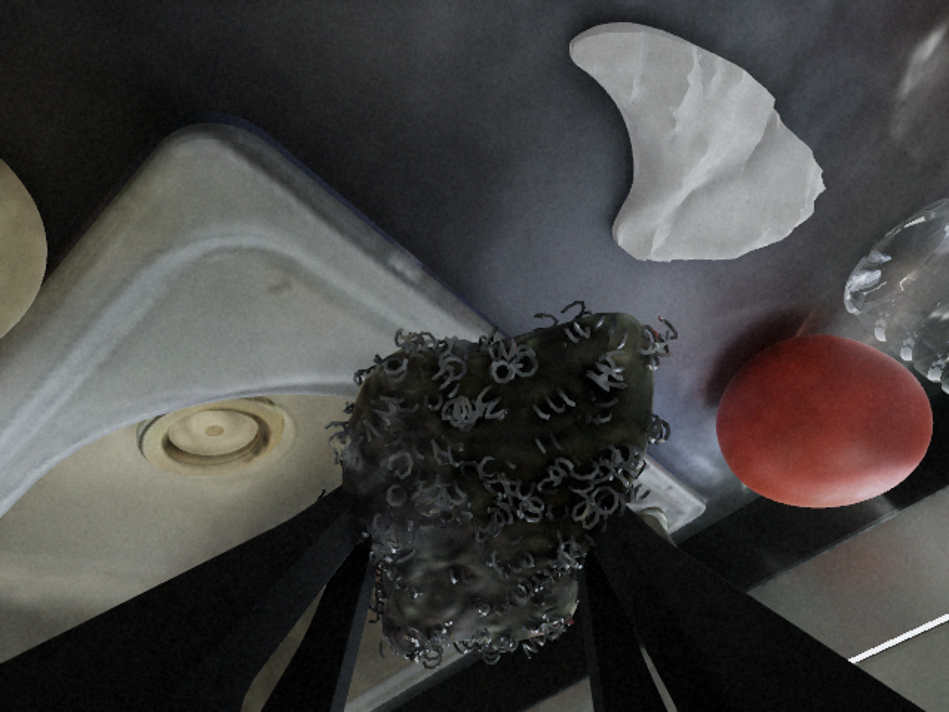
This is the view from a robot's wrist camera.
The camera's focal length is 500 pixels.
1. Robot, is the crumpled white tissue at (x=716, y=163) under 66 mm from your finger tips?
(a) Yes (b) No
b
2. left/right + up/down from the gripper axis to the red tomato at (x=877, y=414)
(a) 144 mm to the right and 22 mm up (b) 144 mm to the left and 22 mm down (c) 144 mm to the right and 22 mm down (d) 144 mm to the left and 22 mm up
c
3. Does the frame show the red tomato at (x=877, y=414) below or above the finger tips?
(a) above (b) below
a
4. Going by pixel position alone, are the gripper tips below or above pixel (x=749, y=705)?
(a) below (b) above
b
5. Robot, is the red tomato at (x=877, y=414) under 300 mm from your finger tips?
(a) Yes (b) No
a
